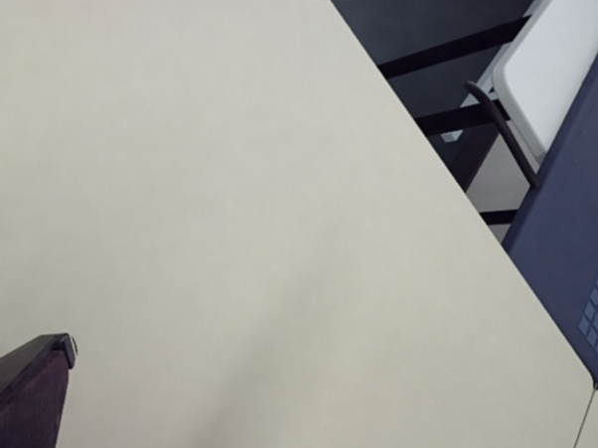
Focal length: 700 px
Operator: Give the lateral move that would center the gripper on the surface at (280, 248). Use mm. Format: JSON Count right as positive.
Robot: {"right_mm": -22}
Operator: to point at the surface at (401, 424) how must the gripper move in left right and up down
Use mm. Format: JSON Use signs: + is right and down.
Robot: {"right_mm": 25, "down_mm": 163}
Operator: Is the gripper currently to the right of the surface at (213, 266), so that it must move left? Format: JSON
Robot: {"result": true}
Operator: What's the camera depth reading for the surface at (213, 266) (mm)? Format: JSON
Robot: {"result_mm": 231}
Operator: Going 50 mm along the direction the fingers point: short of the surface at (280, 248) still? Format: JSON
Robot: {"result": true}
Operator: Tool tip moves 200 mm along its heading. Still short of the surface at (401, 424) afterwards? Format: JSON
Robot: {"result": false}
